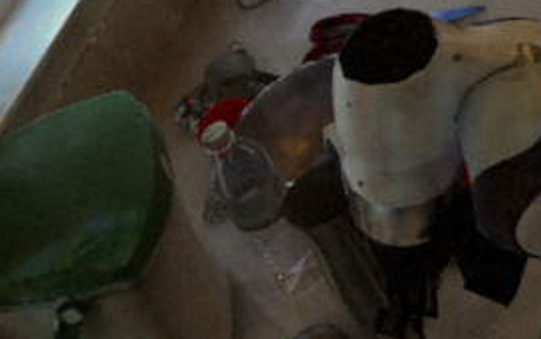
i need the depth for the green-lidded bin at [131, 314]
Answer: 1.26 m
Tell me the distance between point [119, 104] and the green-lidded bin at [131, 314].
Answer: 0.23 m
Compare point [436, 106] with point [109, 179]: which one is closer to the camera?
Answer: Point [436, 106]
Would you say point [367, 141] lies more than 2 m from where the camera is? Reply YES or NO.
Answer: NO
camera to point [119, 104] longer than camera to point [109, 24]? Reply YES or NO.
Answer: NO
